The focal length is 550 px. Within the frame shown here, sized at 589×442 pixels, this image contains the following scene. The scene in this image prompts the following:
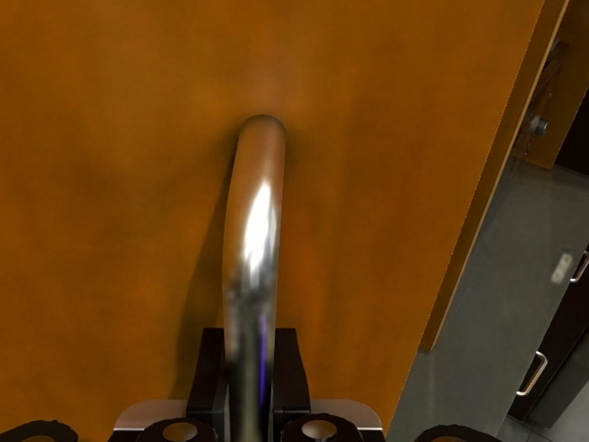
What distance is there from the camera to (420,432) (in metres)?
0.720

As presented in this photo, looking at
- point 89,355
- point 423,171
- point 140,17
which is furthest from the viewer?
point 89,355

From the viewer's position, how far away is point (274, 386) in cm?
9.9

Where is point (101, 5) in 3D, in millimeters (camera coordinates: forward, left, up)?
(86, 31, 34)

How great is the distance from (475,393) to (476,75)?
75.3 centimetres

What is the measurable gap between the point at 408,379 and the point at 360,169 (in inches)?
28.49

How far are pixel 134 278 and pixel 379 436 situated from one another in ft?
0.219

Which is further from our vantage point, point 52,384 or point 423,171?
point 52,384

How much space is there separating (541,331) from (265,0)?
2.893 feet

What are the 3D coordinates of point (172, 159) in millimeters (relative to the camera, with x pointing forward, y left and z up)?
(105, 24, 12)

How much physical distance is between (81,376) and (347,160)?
0.339ft

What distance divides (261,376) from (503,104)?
0.206 ft

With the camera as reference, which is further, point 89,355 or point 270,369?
point 89,355

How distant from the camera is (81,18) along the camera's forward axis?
3.43 inches

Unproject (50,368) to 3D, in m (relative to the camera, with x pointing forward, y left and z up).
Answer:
(0.153, 0.069, -0.042)

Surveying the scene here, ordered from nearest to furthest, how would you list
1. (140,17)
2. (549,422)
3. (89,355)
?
(140,17) < (89,355) < (549,422)

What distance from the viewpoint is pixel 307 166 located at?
0.107 m

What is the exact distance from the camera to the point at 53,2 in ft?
0.280

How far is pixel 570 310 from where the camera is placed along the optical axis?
1383mm

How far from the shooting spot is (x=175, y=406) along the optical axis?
9.7cm

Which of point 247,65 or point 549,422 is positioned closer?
point 247,65

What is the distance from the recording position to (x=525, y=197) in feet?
3.632

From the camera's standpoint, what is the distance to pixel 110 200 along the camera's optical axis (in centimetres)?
11.2
